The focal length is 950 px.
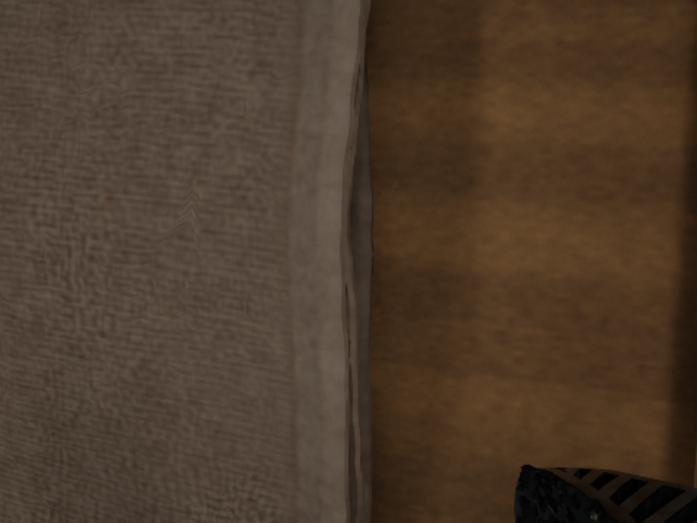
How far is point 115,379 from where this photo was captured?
0.217 metres

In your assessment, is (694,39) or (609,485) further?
(694,39)

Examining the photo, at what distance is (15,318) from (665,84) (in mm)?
153

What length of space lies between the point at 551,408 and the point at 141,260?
0.306 ft

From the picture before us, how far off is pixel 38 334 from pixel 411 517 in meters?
0.097

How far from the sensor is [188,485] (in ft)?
0.712

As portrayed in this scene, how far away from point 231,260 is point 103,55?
5.3cm

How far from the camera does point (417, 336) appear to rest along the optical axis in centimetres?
21.0

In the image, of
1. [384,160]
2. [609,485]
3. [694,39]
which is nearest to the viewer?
[609,485]

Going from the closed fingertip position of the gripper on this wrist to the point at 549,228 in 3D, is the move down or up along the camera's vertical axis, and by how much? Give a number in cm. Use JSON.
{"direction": "up", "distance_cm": 2.8}

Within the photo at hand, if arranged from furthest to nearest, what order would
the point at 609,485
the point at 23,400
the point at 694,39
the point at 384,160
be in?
the point at 23,400
the point at 384,160
the point at 694,39
the point at 609,485

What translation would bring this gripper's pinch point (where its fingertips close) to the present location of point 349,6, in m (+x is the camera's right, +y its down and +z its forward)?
(0.011, -0.070, 0.073)

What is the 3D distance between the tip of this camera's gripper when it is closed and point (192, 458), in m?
0.111

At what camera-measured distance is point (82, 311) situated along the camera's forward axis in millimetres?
215

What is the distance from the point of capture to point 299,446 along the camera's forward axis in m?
0.203

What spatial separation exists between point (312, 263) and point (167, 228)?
3.4 centimetres

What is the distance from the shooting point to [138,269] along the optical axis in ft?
0.678

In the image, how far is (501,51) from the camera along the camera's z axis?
0.194 m

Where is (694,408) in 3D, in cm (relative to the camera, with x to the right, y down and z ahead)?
(6.8, 2.9, 18.8)

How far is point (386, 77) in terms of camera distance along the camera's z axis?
0.204 m

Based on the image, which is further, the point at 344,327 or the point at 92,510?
the point at 92,510

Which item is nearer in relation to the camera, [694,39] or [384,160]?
[694,39]

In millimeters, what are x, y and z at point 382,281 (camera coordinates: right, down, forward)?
(8, 4, 211)

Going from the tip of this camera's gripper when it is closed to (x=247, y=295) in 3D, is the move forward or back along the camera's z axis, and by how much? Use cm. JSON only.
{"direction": "forward", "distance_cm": 8.9}

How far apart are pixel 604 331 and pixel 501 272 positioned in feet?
0.079

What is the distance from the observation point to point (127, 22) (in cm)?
20.1

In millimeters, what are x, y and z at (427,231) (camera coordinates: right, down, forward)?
(17, -6, 205)
